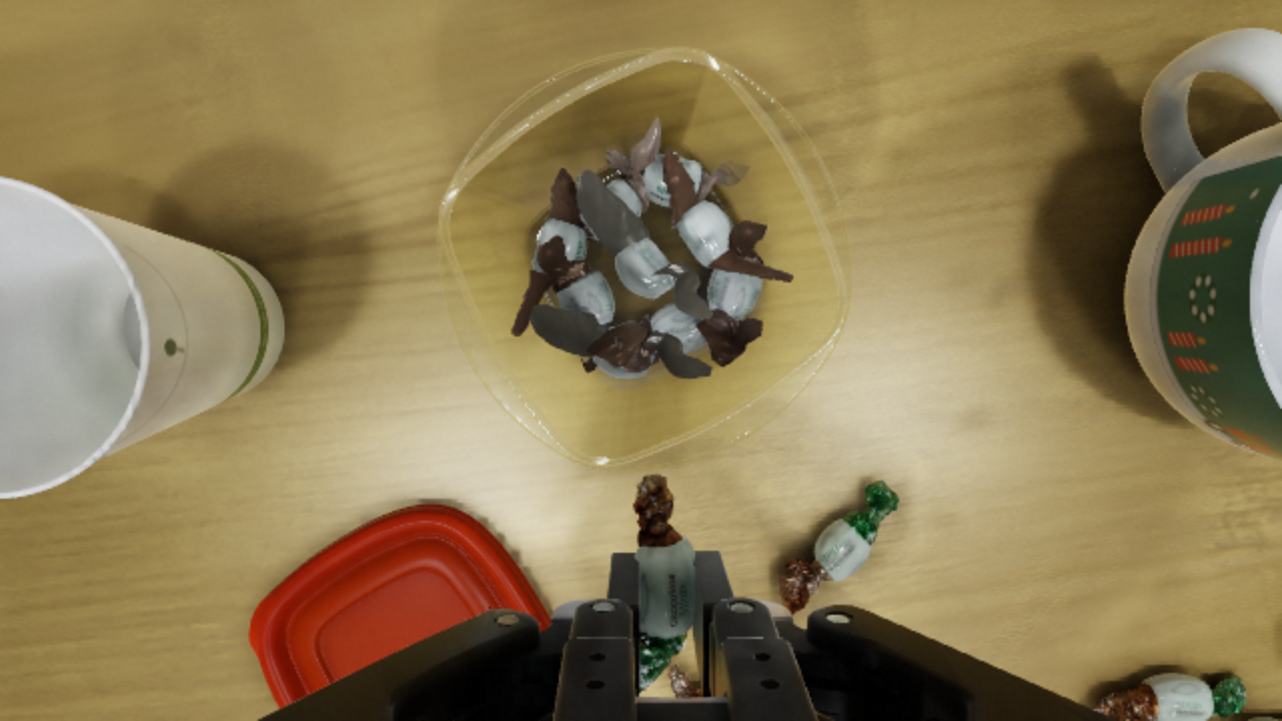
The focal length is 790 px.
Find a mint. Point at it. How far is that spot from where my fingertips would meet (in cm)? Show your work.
Where the fingertips would meet: at (666, 592), depth ≈ 20.5 cm
Mint: at (712, 241), depth ≈ 29.2 cm
Ahead = object depth - fingertip depth = 29.2 - 20.5 = 8.7 cm
Right of the fingertips ≈ 2.0 cm
Down from the fingertips ≈ -10.4 cm
Distance = sqrt(ahead^2 + right^2 + down^2) = sqrt(8.7^2 + 2.0^2 + (-10.4)^2) = 13.7 cm
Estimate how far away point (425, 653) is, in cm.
13.9
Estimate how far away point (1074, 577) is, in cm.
31.8
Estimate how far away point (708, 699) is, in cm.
12.9
